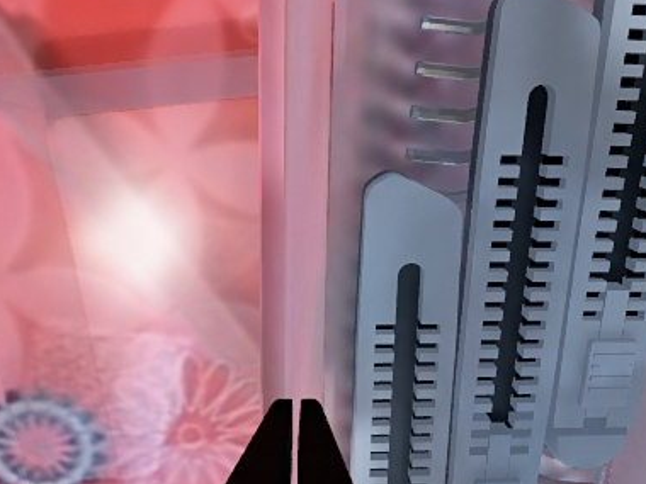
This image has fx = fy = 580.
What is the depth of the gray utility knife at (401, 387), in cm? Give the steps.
Real span: about 2.4 cm
Edge pixels: (351, 384), (452, 390)
Apparent span = sqrt((452 - 351)^2 + (390 - 384)^2) = 101 px
Depth = focal length * real span / apparent span = 580 * 2.4 / 101 = 13.8 cm
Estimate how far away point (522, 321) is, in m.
0.14
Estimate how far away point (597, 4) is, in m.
0.13
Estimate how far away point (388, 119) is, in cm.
14.0
